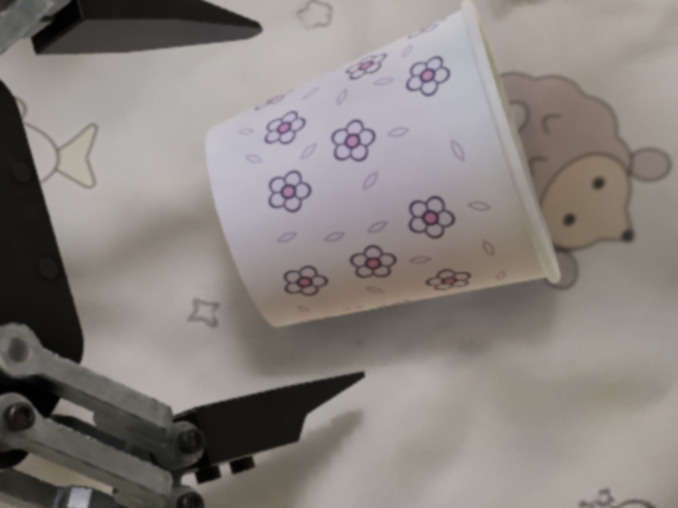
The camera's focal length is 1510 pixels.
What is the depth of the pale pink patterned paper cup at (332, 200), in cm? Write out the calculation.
Actual size ~ 7.3 cm
Endpoints: (225, 236), (519, 138)
Size in pixels = sqrt((519 - 225)**2 + (236 - 138)**2) = 310 px
Depth = focal length * actual size / size in pixels = 1510 * 7.3 / 310 = 35.6 cm
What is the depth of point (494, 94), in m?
0.340
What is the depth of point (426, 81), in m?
0.349
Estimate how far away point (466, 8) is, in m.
0.358
